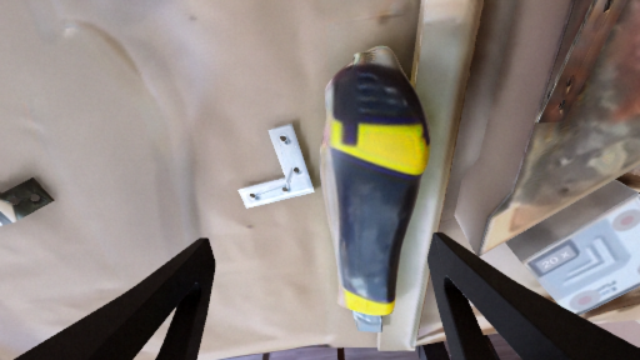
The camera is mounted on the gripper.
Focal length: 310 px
Pixel (x=583, y=321) sits 6cm from the camera.
The distance between the lens and the grey bent bracket at (x=8, y=216) is 17cm.
Looking through the camera, pixel (x=419, y=145) is about 13cm away.
In camera coordinates, pixel (x=508, y=39) has a depth of 13cm.
Measured from the camera, the farther of pixel (x=498, y=129) and pixel (x=293, y=186) is pixel (x=293, y=186).
The z-distance from the camera to pixel (x=519, y=246) is 16cm.
